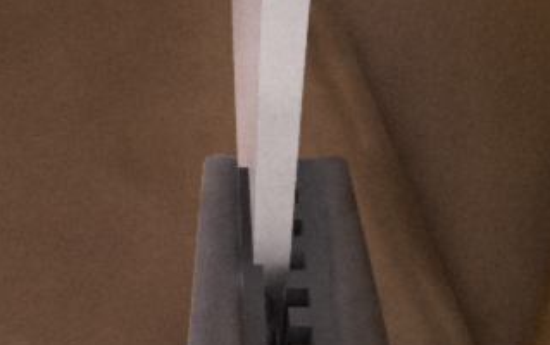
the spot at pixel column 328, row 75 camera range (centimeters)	21.1
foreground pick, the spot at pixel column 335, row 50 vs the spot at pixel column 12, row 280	spot at pixel column 12, row 280
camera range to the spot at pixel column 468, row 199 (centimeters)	15.8
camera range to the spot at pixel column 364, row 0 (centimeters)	20.0
